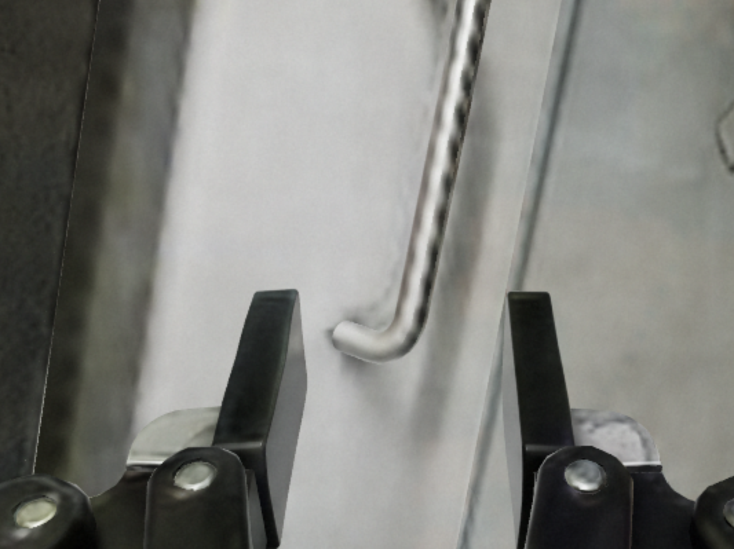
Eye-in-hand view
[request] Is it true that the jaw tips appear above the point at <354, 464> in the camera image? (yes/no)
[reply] Yes
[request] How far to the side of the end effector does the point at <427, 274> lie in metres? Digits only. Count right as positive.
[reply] 0.003
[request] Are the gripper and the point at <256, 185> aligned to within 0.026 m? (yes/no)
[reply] No
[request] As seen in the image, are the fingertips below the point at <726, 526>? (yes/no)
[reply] No
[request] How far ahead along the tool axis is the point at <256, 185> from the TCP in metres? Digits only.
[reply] 0.075
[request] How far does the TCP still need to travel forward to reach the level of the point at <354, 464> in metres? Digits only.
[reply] 0.071
